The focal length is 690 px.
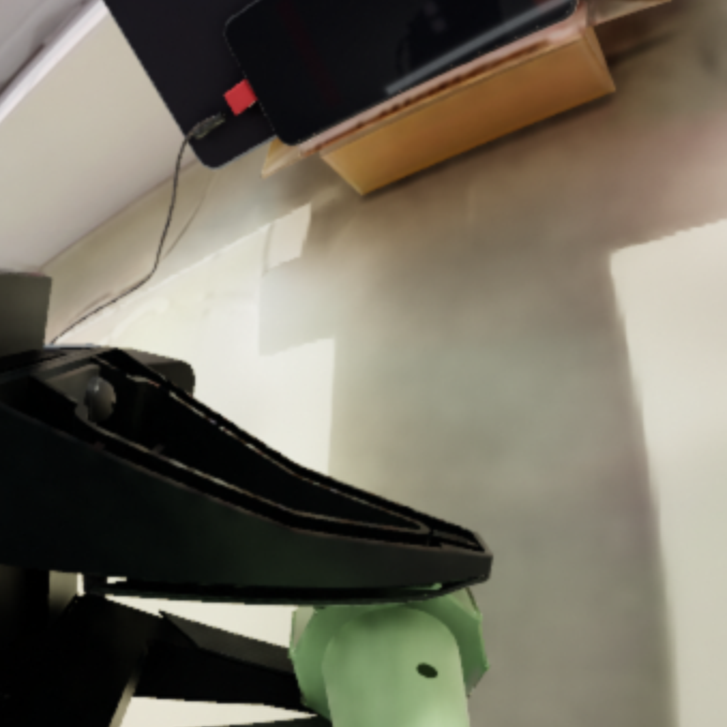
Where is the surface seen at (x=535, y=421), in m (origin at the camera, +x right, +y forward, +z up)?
(0.061, 0.241, -0.021)

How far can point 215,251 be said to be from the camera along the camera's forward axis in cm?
43.7

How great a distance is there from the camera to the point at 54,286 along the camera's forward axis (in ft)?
2.011

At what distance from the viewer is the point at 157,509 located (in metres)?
0.079

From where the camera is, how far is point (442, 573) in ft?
0.325

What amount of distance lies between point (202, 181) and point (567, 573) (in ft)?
1.321

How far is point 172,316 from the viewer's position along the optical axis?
1.429ft

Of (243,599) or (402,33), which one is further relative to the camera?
(402,33)

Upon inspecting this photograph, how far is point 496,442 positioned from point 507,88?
0.158 m

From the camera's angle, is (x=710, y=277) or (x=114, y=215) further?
(x=114, y=215)

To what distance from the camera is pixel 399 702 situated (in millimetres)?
78

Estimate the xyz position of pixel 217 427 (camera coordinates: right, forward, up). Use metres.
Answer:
(-0.026, 0.119, -0.011)

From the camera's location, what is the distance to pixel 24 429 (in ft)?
0.234

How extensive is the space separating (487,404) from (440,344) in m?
0.039

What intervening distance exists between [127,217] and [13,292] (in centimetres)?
50.5

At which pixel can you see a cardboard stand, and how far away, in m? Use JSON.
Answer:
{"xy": [571, 63], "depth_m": 0.271}

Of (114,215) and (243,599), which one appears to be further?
(114,215)

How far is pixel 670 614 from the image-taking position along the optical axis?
0.182 metres
